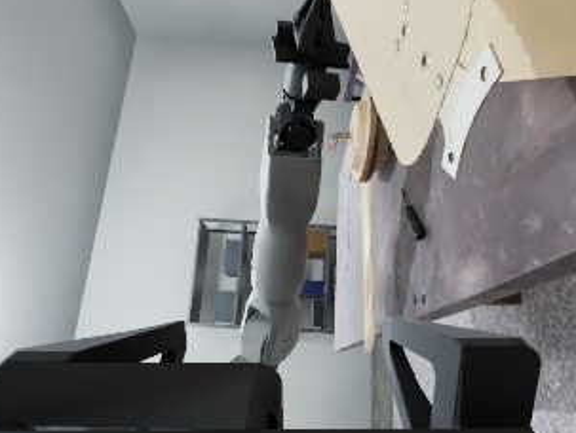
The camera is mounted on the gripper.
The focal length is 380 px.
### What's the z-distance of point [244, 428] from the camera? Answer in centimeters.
6.9 cm

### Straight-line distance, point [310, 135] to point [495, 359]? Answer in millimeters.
546 mm

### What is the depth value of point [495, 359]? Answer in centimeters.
8.8 cm

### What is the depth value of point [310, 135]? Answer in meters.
0.609 m

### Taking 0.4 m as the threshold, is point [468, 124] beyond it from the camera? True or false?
False

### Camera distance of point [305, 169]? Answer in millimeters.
619 mm

